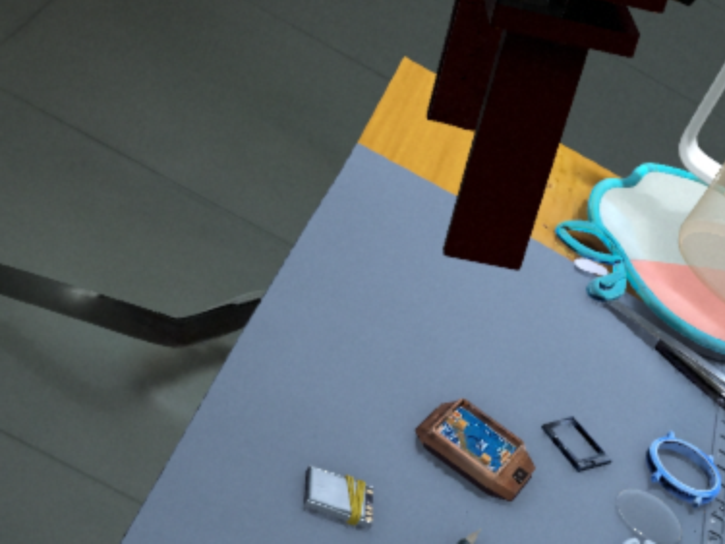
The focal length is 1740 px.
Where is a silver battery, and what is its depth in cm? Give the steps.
Location: (331, 488)
Edges: (305, 485), (349, 500)
Size in pixels = √((349 - 305)² + (500 - 485)²) = 46 px
Actual size ≈ 2.0 cm
Distance from the camera = focal length · actual size / size in pixels = 1740 · 2.0 / 46 = 75.7 cm
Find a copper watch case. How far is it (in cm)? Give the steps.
Location: (503, 475)
Edges: (431, 413), (526, 483)
Size in pixels = √((526 - 431)² + (483 - 413)²) = 118 px
Actual size ≈ 5.6 cm
Distance from the camera = focal length · actual size / size in pixels = 1740 · 5.6 / 118 = 82.6 cm
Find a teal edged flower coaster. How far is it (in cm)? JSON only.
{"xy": [631, 237], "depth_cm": 105.1}
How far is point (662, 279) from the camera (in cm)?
102.6
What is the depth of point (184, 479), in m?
0.712
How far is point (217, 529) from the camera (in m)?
0.698
